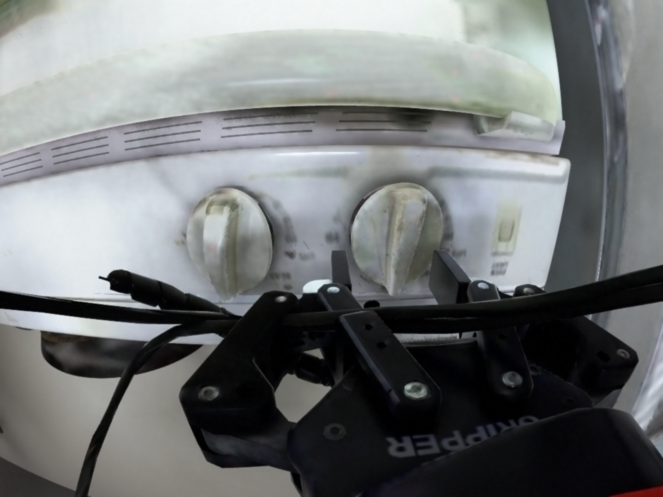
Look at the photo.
The straight-line distance between the burner knob at <390, 251> and the point at <100, 441> is 0.148 m.
The burner knob at <390, 251> lies at roughly 0.165 m from the camera.
The point at <590, 486> appears at a camera distance of 0.026 m.
The point at <119, 60> lies at roughly 0.110 m from the camera.
Between the point at <53, 206> and the point at <100, 441>, the one more in the foreground is the point at <100, 441>.
